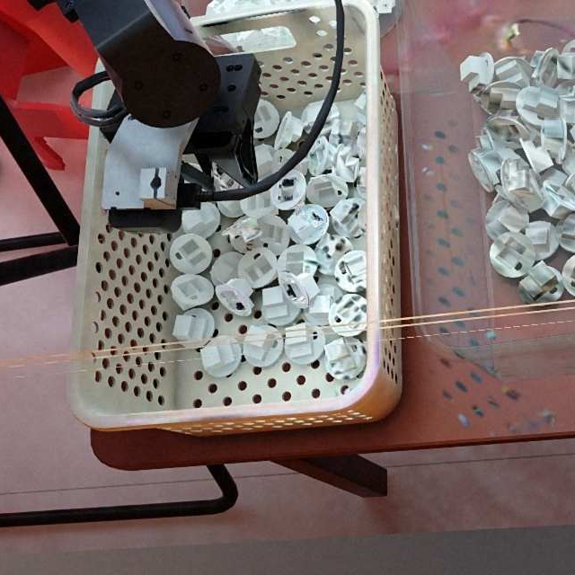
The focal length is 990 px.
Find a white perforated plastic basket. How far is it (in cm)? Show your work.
Location: (379, 369)
Opposite edges: (70, 407), (401, 372)
Apparent size = sqrt((401 - 70)**2 + (407 - 372)**2) = 333 px
Actual size ~ 22.5 cm
Depth = focal length * actual size / apparent size = 990 * 22.5 / 333 = 66.9 cm
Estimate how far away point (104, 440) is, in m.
0.78
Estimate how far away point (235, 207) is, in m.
0.81
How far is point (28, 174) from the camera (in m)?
0.93
